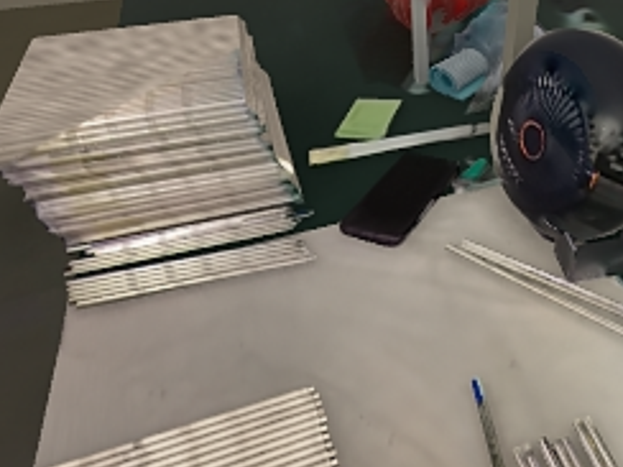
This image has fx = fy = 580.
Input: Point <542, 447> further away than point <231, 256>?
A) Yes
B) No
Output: B) No
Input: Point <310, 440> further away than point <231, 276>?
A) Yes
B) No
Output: B) No
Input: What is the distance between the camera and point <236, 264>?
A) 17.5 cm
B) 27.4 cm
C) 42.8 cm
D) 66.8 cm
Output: D) 66.8 cm
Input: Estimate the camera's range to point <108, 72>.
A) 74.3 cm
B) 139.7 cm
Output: A) 74.3 cm
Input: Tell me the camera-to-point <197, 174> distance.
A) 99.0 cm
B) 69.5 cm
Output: B) 69.5 cm
